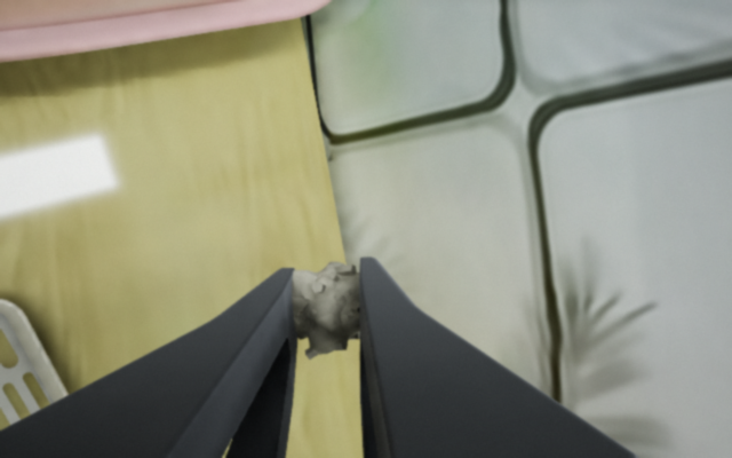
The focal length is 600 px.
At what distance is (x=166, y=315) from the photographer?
408 mm

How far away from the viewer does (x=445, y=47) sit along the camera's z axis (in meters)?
0.358

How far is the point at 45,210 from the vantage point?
371 mm

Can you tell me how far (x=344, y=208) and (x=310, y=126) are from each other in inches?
2.69

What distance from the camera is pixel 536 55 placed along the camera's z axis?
304 mm

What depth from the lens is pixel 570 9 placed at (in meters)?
0.282

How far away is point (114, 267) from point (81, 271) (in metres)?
0.020

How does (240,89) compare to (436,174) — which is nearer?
(436,174)

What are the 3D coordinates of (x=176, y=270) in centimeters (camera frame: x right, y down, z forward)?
(-12.9, 2.8, 41.1)

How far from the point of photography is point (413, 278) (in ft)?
1.421

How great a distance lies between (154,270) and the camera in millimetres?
404

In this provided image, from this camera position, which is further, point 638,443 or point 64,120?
point 64,120

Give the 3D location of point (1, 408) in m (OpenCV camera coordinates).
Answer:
(-0.215, 0.106, 0.357)

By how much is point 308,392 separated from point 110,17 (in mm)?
294

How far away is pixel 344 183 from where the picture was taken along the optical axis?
457mm

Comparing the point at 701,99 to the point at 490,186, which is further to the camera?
the point at 490,186

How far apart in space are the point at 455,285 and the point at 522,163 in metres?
0.102
